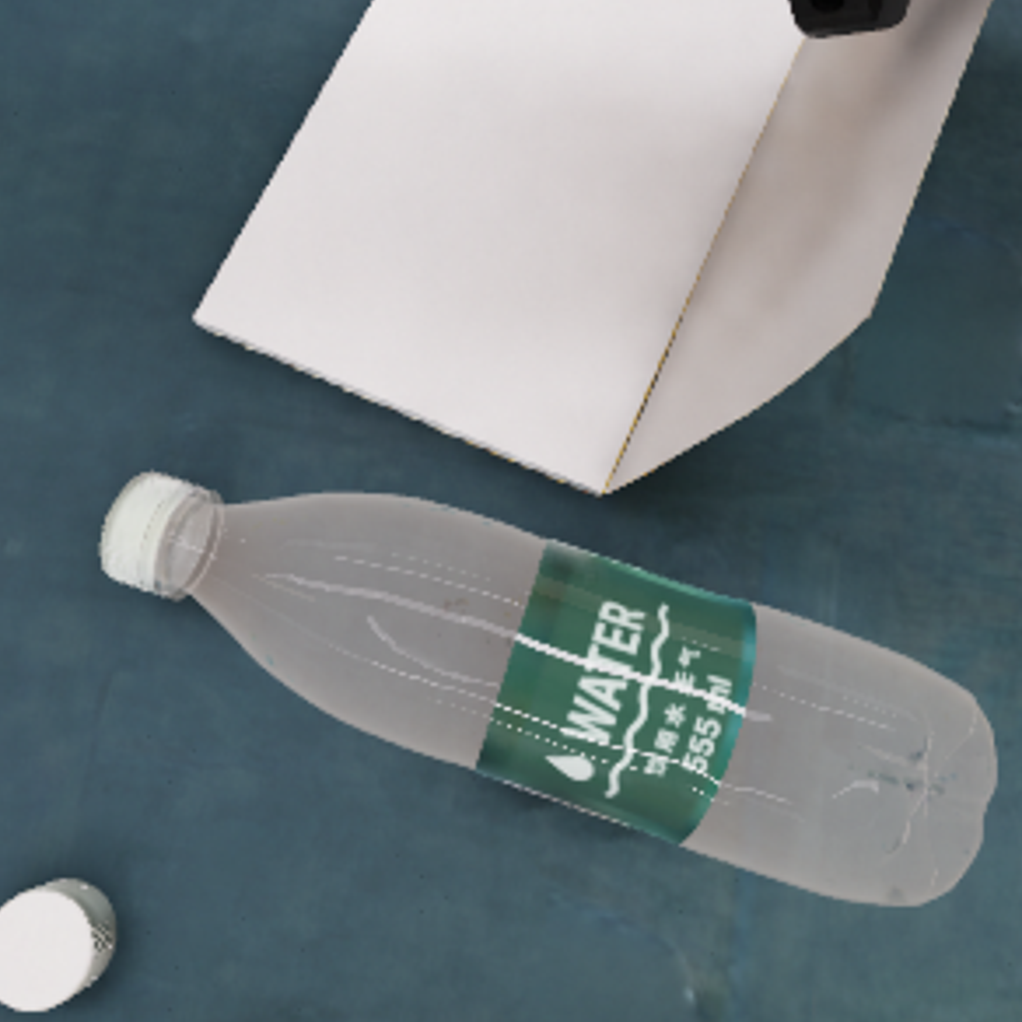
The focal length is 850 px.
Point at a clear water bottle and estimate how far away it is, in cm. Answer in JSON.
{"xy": [502, 645], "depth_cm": 20.0}
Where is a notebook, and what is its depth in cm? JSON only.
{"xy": [537, 36], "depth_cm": 30.1}
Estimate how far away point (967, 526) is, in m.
0.271
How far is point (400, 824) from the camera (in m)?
0.251
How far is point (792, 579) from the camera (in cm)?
26.7
